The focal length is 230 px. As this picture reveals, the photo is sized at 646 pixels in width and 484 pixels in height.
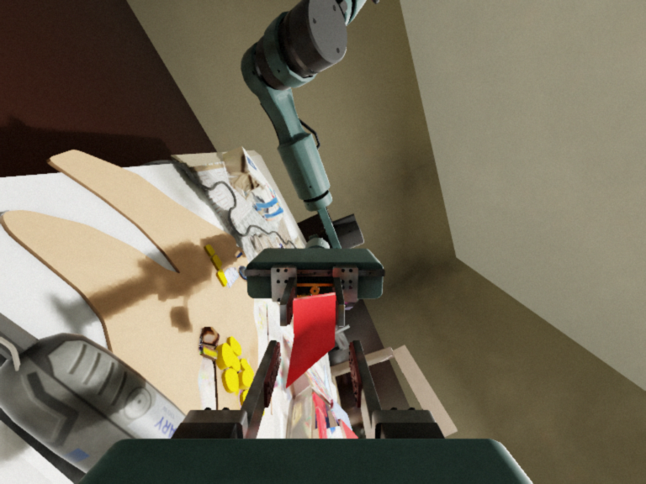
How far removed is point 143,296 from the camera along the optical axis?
22.4 cm

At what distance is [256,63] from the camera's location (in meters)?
0.32

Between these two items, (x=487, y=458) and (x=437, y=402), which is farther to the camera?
(x=437, y=402)

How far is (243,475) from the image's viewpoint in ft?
0.25

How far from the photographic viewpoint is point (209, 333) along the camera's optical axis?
28.2 centimetres

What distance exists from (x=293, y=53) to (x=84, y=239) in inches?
10.34

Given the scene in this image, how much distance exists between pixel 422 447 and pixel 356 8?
440 mm

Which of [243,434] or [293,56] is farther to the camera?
[293,56]

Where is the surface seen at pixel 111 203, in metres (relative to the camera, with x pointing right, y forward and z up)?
(-0.214, 0.235, 0.039)

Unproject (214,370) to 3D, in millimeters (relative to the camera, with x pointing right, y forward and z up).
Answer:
(-128, 274, -151)

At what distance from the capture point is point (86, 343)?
0.14 metres

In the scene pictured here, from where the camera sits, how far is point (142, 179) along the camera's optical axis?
29.4 centimetres

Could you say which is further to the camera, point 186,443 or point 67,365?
point 67,365

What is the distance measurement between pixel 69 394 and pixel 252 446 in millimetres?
111

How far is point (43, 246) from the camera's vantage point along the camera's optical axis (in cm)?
16.6

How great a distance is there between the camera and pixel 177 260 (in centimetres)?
29.1

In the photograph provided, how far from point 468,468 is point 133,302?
26.0 cm
